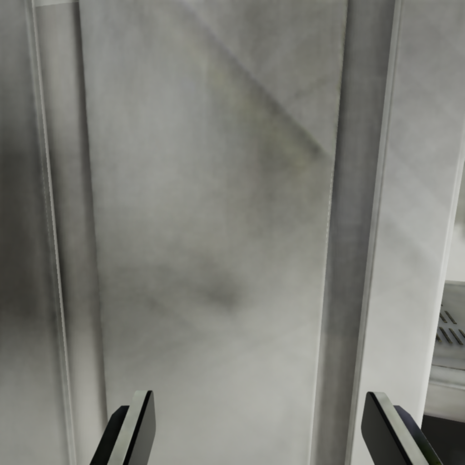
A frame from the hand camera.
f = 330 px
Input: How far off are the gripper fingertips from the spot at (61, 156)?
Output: Close to 0.215 m.
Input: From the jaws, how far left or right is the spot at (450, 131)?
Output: Looks like 0.096 m right.
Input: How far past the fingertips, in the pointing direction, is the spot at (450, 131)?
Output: 0.047 m from the fingertips.
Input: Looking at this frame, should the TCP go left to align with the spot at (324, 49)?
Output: no
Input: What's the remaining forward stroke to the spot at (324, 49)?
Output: Close to 0.069 m.
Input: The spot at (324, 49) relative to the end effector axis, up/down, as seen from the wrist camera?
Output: 0.149 m up.
